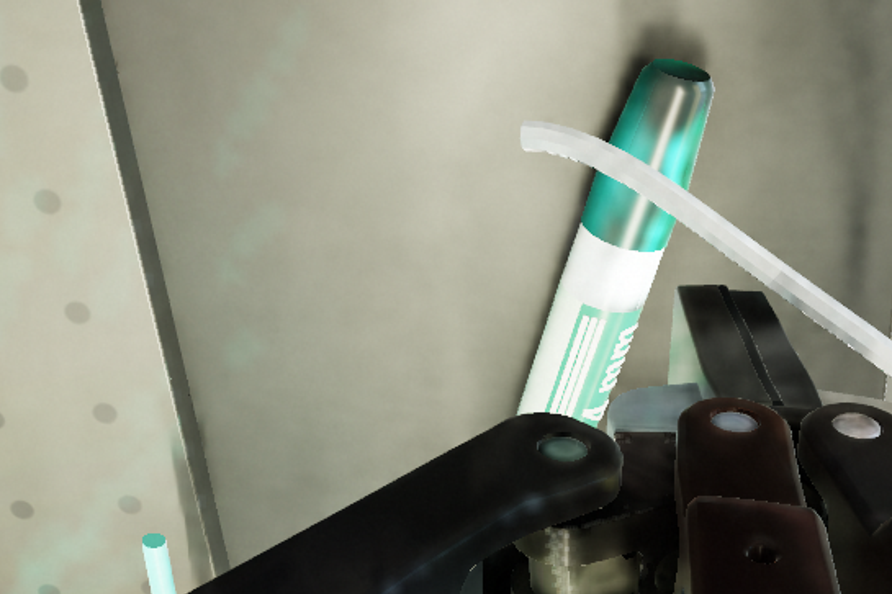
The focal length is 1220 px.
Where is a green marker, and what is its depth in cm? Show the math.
Location: (591, 277)
Opposite edges: (548, 317), (629, 345)
Size in the image = sqrt((629 - 548)**2 + (345 - 317)**2) = 86 px
Actual size ~ 1.8 cm
Depth = focal length * actual size / size in the image = 1220 * 1.8 / 86 = 25.5 cm
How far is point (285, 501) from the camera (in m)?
0.29
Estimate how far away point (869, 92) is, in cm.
23.5
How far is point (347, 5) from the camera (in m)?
0.23
